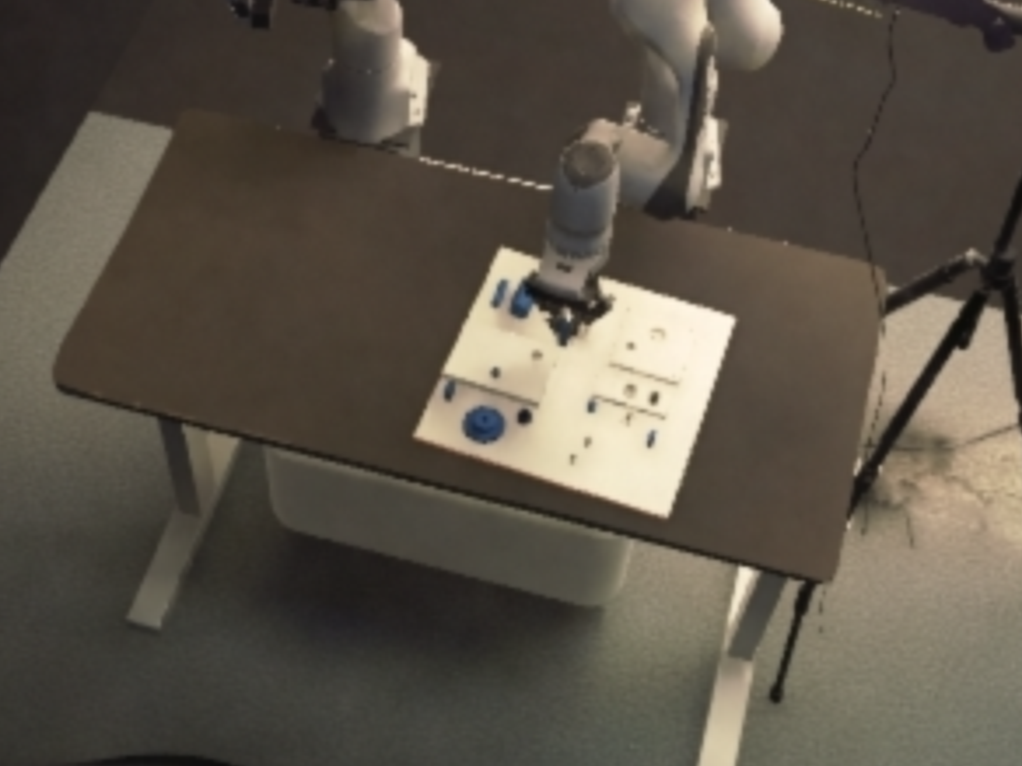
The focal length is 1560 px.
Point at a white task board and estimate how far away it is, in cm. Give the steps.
Pixel: (603, 452)
Edges: (459, 340), (703, 419)
Apparent size = sqrt((703 - 459)**2 + (419 - 340)**2) = 256 px
Actual size ~ 38.1 cm
Distance = focal length * actual size / apparent size = 1560 * 38.1 / 256 = 232.2 cm
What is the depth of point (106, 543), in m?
3.138
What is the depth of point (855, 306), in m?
2.426
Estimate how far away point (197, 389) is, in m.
2.314
